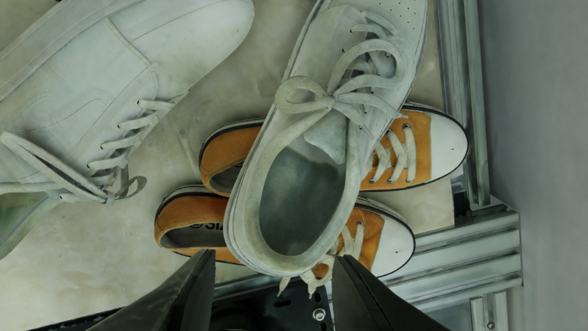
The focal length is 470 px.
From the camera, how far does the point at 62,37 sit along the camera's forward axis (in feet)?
1.016

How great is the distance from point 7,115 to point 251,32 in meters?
0.202

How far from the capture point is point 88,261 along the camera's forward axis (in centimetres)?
45.0

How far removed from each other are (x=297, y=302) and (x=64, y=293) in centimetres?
22.8

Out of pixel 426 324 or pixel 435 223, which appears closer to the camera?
pixel 426 324

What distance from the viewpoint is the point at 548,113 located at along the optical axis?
1.381 feet

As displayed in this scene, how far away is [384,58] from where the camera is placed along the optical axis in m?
0.331

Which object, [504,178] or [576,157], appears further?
[504,178]

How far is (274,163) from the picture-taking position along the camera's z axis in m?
0.364

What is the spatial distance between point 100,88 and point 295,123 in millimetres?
136

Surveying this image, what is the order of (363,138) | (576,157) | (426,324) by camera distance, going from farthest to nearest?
(576,157) → (363,138) → (426,324)

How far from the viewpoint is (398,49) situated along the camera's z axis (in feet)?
1.089

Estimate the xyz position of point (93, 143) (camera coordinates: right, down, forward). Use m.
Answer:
(-0.137, -0.015, 0.321)

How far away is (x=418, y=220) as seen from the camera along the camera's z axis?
487 mm

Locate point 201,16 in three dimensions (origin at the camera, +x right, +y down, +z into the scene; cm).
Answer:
(-6.3, -10.2, 32.0)

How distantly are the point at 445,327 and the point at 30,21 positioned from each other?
0.415 meters

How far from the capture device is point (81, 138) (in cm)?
31.8
